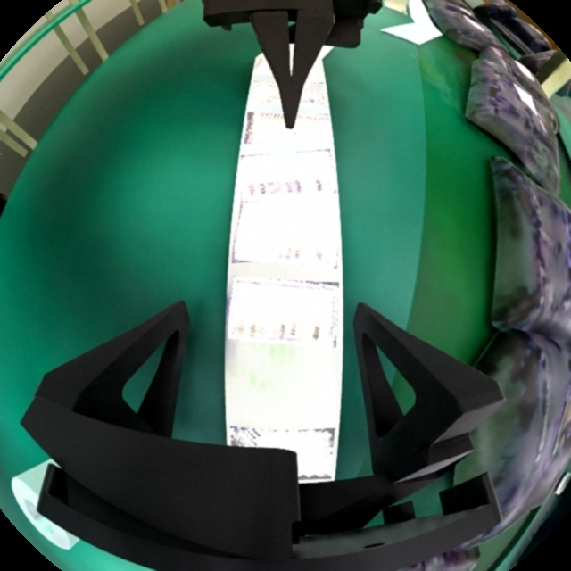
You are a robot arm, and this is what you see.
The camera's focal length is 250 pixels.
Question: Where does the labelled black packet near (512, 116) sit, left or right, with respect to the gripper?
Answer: right

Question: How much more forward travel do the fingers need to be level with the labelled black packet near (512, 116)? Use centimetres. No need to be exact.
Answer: 13

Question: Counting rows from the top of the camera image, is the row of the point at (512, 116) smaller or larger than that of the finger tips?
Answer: Smaller

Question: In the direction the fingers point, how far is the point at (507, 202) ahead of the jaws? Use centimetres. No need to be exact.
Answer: 7

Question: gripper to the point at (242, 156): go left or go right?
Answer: left

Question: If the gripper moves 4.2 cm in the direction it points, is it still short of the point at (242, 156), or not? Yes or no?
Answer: Yes

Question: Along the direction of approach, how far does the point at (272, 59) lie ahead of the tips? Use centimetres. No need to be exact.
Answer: 6

